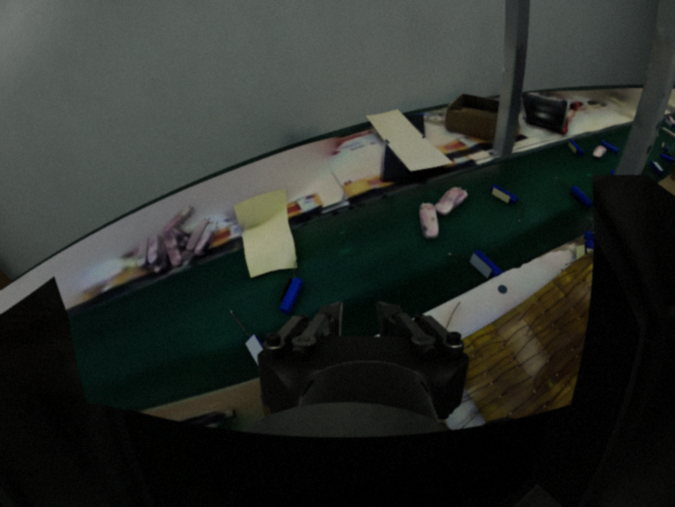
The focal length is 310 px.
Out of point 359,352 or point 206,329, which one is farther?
point 206,329

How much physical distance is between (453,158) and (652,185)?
0.779 m

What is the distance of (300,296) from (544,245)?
486mm

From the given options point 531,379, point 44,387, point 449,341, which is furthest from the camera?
point 531,379

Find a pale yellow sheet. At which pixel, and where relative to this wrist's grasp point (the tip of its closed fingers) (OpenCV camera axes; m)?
[271,227], offset (-0.156, -0.094, 0.393)

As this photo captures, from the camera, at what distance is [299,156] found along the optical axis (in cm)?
80.9

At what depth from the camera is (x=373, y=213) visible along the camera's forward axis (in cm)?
64.7

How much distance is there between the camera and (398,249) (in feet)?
1.882

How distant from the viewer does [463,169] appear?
26.90 inches

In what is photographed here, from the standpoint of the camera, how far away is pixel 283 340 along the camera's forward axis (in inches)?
5.10

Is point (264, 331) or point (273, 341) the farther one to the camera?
point (264, 331)

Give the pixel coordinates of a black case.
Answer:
(548,110)

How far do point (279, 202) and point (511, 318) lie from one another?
20.67 inches

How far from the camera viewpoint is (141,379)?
1.528 ft

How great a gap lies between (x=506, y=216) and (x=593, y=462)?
66.9cm

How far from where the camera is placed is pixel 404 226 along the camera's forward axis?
60.9 cm

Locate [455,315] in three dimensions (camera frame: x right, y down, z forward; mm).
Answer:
(181, 95, 444)

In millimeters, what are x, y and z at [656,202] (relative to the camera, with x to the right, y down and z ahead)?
(16, -3, 10)

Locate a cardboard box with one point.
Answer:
(480, 117)

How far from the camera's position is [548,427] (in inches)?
0.58
